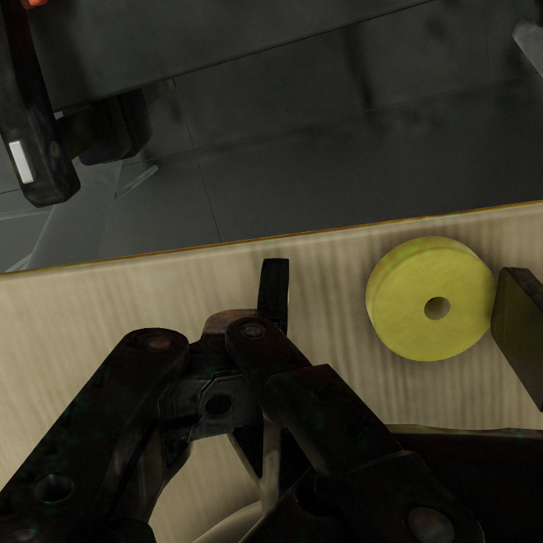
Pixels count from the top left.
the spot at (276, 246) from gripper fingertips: 3.5 cm.
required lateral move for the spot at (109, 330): Left.
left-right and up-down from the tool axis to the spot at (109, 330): 8.6 cm to the left, 2.1 cm down.
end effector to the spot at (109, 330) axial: 0.9 cm.
